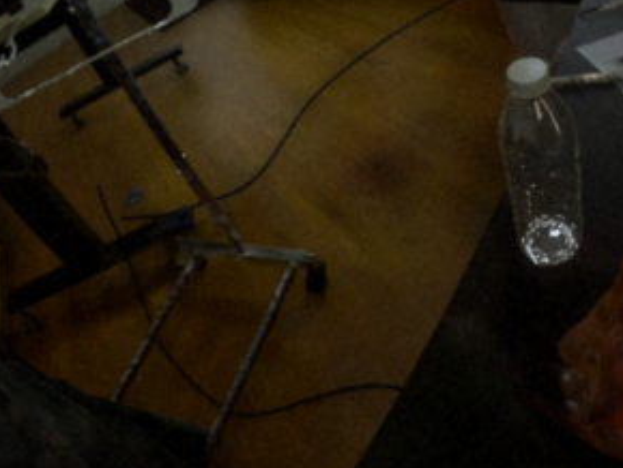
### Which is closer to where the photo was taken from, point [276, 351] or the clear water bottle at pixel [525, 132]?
The clear water bottle at pixel [525, 132]

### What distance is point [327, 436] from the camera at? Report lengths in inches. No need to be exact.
36 in

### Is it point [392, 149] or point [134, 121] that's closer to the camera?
Point [392, 149]

